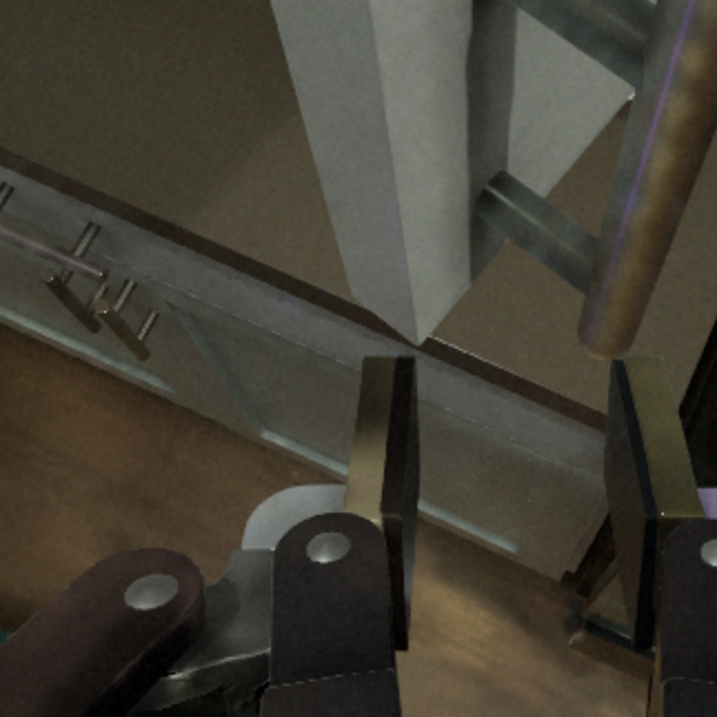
Which is the far one, point (551, 289) or point (567, 609)?
Answer:
Point (567, 609)
Could you estimate how far point (260, 114) is from the camera?
Answer:
Around 30.8 inches
Straight-line distance, point (165, 662) to point (218, 531)?
Answer:
Around 60.3 inches
Now determine: point (245, 429) or point (398, 365), which is farther from the camera?
Answer:
Point (245, 429)
Pick the farther one: point (218, 531) or point (165, 662).
Answer:
Point (218, 531)
If I drew a straight line from point (260, 114) to point (567, 609), how long would it be?
Answer:
Around 38.2 inches
